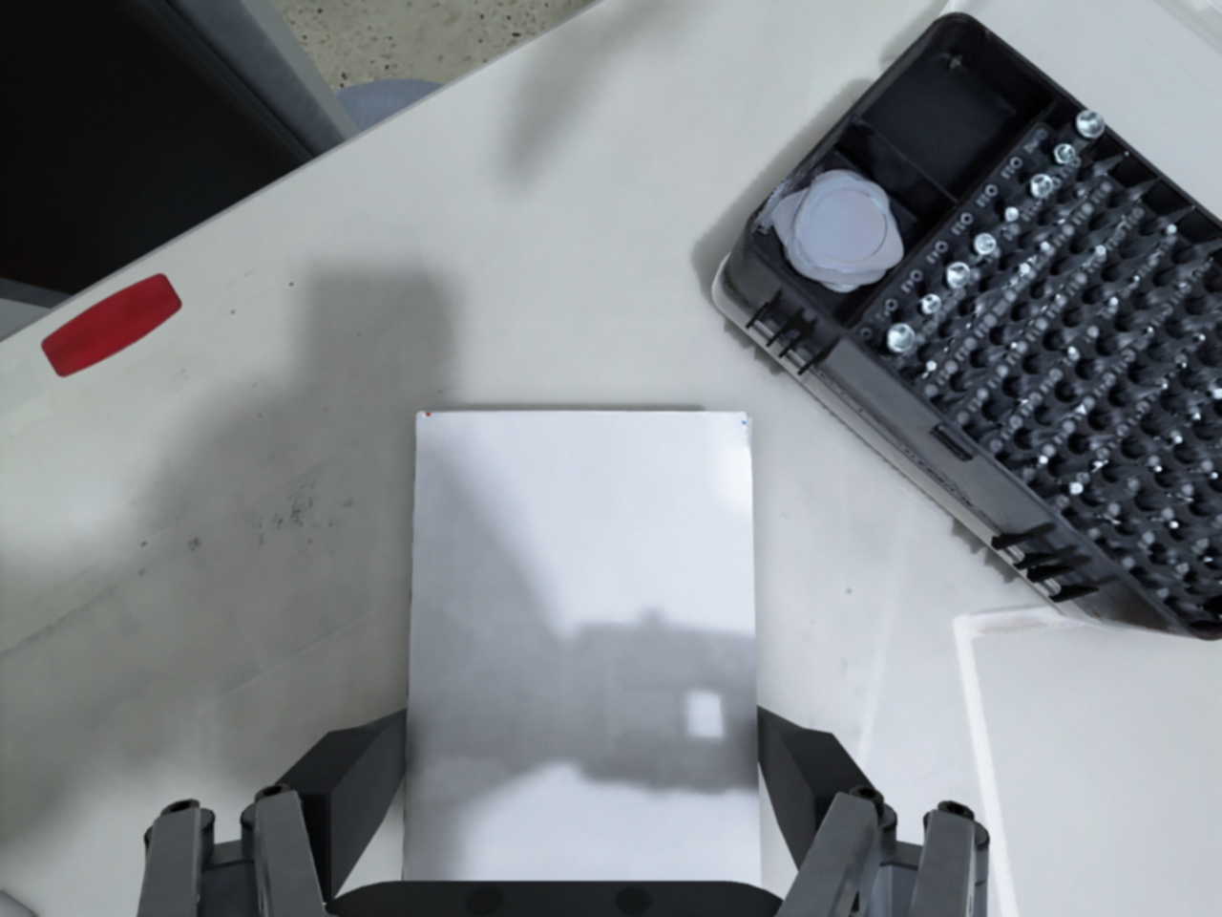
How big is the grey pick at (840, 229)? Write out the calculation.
Physical size ≈ 2.8 cm
Edges: (807, 196), (881, 270)
Size in pixels = sqrt((881 - 807)^2 + (270 - 196)^2) = 105 px
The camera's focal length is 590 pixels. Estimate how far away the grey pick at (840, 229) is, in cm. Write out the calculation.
Distance = focal length * physical size / size in pixels = 590 * 2.8 / 105 = 15.7 cm
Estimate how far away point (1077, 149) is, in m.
0.157
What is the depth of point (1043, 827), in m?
0.179
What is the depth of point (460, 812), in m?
0.147
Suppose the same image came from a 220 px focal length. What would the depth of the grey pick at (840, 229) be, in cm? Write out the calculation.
Distance = focal length * physical size / size in pixels = 220 * 2.8 / 105 = 5.9 cm
